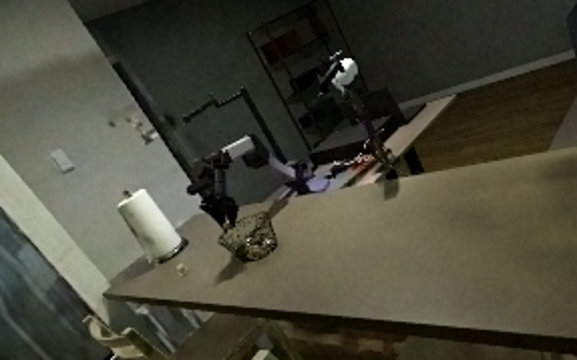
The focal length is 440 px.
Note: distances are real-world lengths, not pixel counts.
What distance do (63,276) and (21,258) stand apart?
189 mm

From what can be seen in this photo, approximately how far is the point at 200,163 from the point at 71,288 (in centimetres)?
93.3

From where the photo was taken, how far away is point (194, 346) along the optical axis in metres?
1.815

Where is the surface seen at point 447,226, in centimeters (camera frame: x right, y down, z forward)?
(40.5, 12.0, 103.1)

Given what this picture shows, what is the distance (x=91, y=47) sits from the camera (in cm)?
295.0

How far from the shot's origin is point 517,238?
844mm

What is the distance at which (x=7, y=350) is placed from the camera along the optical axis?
1790mm

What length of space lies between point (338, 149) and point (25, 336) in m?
1.634

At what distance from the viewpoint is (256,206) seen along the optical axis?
2067 millimetres

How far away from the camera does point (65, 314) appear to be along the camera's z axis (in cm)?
193.5

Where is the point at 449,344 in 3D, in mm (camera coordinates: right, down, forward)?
(434, 440, 1069)

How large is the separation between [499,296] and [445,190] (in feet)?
1.704

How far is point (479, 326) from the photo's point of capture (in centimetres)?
69.1

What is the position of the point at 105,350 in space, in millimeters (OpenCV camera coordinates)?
(-776, 769, 2000)

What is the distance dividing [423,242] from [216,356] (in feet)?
3.309

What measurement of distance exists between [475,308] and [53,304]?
69.62 inches

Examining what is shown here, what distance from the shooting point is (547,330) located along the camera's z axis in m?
0.608

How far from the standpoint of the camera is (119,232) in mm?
2864
